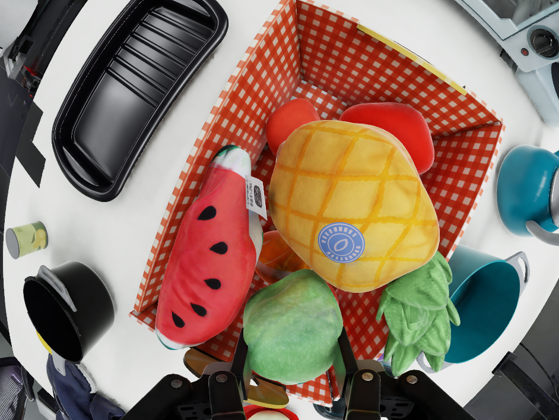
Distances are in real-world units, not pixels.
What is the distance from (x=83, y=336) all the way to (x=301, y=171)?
0.284 metres

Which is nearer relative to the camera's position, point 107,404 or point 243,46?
point 243,46

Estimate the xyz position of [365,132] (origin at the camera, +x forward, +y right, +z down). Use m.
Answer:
(0.099, 0.036, -0.033)

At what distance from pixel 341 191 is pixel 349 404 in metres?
0.083

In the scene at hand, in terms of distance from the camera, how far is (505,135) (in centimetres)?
21.6

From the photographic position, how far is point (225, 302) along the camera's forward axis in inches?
5.63

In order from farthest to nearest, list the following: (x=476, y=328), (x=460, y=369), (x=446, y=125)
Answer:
(x=460, y=369), (x=476, y=328), (x=446, y=125)

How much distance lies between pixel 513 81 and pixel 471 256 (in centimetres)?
26.0

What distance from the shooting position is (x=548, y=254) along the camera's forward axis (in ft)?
0.767

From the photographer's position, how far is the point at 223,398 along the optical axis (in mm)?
75

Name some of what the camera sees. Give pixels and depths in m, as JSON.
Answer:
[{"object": "small can", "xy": [29, 239], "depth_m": 0.226}, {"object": "red watermelon plush", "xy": [226, 216], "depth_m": 0.137}, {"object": "black baking tray", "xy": [140, 93], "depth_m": 0.227}, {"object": "teal kettle", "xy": [524, 201], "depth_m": 0.181}, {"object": "black pot", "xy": [63, 292], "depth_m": 0.181}, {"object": "plush fruit", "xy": [370, 233], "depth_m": 0.094}]

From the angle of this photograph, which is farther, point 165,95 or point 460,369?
point 460,369

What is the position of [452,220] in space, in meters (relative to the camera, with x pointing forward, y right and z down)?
(0.144, 0.118, 0.008)

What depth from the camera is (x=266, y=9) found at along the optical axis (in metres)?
0.211

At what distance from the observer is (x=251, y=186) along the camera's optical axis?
0.132 m

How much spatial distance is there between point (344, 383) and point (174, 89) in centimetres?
25.1

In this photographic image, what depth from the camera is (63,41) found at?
22.0 centimetres

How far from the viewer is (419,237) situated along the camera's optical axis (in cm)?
9.2
